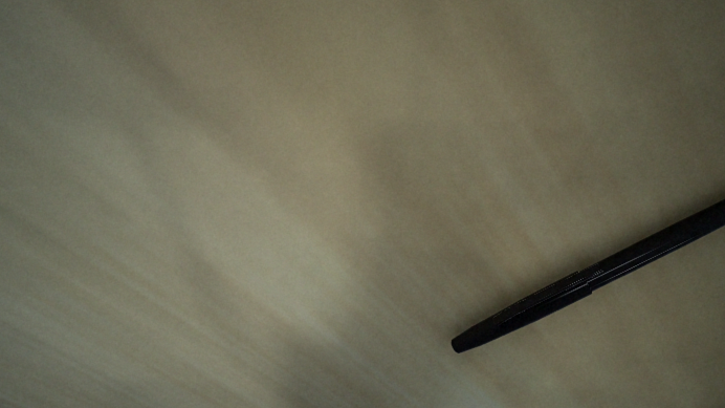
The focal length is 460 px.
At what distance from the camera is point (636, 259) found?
17.4 cm

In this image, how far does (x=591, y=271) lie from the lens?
0.578 ft

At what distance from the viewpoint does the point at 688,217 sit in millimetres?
172

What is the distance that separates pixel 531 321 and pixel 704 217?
72 millimetres

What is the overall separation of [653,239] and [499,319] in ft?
0.21

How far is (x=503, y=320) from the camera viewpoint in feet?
0.60

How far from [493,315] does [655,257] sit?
6.3 cm

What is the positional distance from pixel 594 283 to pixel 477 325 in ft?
0.16

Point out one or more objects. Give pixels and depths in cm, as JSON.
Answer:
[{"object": "black pen", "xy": [554, 300], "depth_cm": 18.0}]

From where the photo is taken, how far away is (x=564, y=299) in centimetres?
18.0

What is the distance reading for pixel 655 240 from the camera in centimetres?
17.3

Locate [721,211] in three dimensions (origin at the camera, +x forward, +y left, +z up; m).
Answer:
(0.167, -0.130, -0.003)

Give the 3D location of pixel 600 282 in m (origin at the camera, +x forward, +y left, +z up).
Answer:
(0.177, -0.092, -0.030)

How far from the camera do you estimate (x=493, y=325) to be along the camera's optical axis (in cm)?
18.7

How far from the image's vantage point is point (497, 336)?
187mm
